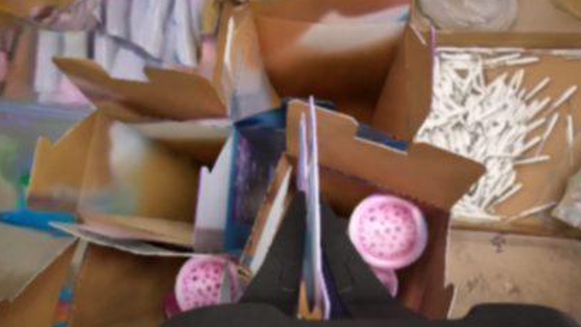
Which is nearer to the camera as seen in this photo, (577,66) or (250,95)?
(250,95)

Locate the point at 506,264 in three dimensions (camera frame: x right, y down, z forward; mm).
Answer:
(366, 171, 599)

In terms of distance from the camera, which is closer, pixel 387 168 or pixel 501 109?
pixel 387 168

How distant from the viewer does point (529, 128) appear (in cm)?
63.0

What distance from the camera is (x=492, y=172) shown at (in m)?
0.612

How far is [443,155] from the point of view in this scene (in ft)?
0.621

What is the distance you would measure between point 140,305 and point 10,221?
57.3cm

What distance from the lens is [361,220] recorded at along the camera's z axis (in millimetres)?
254

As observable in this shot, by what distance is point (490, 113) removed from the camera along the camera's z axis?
624 mm

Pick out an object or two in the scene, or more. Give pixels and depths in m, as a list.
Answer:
- open box (157,172): 0.376 m

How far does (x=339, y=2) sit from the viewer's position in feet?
0.833

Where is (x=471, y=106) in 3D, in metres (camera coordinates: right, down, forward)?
(0.321, -0.101, 0.634)

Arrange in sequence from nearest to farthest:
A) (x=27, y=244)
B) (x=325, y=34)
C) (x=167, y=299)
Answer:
(x=325, y=34) < (x=167, y=299) < (x=27, y=244)

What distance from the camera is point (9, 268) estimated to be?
0.703 meters

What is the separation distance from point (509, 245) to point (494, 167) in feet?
0.449

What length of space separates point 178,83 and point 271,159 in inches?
7.52

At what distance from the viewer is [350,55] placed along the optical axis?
316 mm

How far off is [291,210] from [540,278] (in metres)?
0.643
